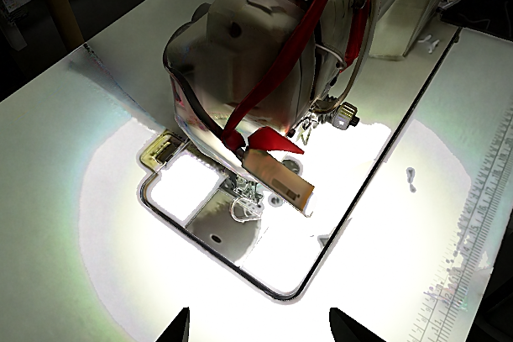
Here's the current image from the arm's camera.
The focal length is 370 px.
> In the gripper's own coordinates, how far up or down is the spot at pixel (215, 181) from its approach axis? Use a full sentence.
The gripper's vertical error to the spot at pixel (215, 181), expressed in its own frame, is 1.6cm down.
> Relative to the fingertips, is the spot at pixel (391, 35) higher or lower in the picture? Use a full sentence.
In the picture, the spot at pixel (391, 35) appears higher than the fingertips.
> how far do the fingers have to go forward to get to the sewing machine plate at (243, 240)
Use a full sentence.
Along the gripper's pointing direction, the sewing machine plate at (243, 240) lies ahead of the fingertips by 22.0cm.
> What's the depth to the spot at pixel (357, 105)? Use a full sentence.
The distance from the camera to the spot at pixel (357, 105) is 43.5cm.
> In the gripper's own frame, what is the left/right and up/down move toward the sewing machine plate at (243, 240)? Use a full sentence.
In the gripper's own frame, pointing the fingers straight at the sewing machine plate at (243, 240) calls for a shift of 1.0cm right and 6.3cm down.
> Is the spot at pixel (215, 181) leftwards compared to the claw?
Yes.
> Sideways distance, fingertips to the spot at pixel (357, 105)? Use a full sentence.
The horizontal offset in the image from the tool tip to the spot at pixel (357, 105) is 15.0cm right.
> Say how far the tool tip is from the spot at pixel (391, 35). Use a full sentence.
Measured from the fingertips, the spot at pixel (391, 35) is 43.9cm away.
